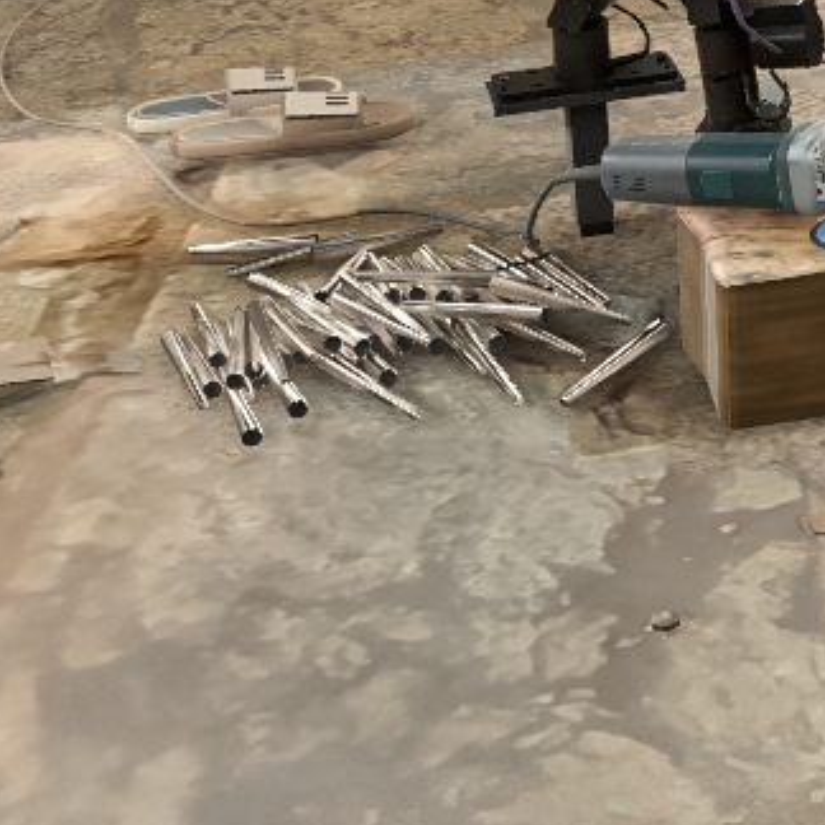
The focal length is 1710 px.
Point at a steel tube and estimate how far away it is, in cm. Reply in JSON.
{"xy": [617, 360], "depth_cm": 165.3}
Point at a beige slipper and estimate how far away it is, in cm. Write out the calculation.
Pixel: (311, 110)
Edges: (170, 132), (414, 109)
Span in the image = sqrt((414 - 170)^2 + (132 - 109)^2) = 245 px
Actual span: about 33.9 cm
Depth = focal length * actual span / span in the image = 1710 * 33.9 / 245 = 236.6 cm
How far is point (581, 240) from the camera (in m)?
1.943
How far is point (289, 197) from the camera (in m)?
2.161
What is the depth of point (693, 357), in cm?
165.6
